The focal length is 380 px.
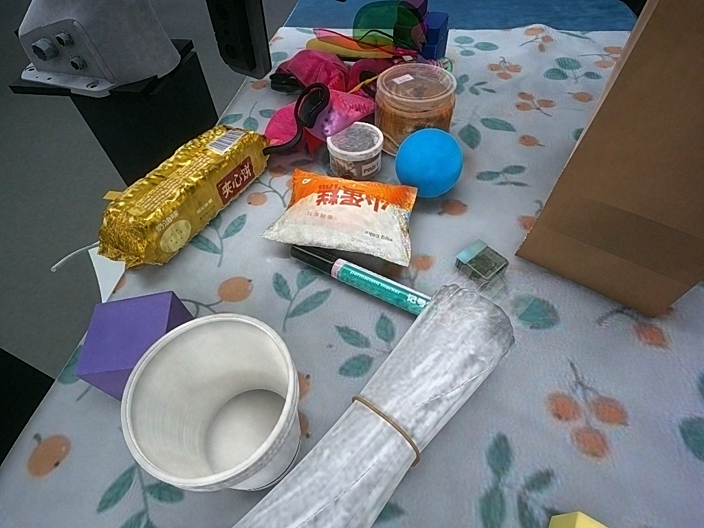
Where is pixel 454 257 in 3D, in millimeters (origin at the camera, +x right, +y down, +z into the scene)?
(90, -6, 328)

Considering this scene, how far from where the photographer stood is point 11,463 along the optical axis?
23.5 centimetres

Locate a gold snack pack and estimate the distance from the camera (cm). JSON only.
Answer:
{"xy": [152, 229], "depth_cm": 30.4}

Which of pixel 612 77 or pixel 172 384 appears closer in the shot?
pixel 172 384

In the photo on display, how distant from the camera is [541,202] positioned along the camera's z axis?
367 mm

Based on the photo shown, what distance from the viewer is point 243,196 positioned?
387 millimetres

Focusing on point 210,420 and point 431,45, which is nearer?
point 210,420

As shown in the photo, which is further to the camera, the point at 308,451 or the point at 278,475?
the point at 308,451

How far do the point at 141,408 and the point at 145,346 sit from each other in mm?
67

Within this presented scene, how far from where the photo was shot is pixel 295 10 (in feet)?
2.31

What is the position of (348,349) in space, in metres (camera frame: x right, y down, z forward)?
(-0.002, 0.063, 0.278)

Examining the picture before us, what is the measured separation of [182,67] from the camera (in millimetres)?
581

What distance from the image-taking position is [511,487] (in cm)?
22.1

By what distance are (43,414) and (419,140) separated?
34.9 cm

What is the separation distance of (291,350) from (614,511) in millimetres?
217

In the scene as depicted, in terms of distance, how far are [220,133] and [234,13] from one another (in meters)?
0.24

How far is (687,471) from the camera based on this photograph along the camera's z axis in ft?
0.73

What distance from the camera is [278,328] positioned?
290mm

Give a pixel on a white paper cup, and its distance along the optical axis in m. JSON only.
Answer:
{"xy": [222, 427], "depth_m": 0.229}

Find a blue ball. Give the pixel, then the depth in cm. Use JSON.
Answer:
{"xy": [439, 161], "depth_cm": 32.8}
